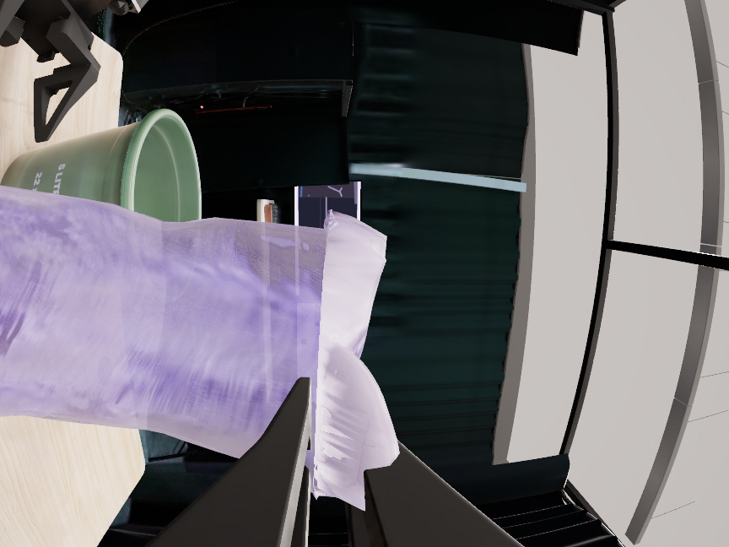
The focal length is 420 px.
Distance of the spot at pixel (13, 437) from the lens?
0.334 metres.

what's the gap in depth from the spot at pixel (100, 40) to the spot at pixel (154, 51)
1.022 metres.

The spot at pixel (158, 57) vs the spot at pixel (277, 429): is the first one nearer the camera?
No.

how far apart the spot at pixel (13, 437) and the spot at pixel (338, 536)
1.576 metres.

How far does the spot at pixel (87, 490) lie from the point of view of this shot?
0.473 metres.

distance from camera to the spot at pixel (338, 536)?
1.556 metres.

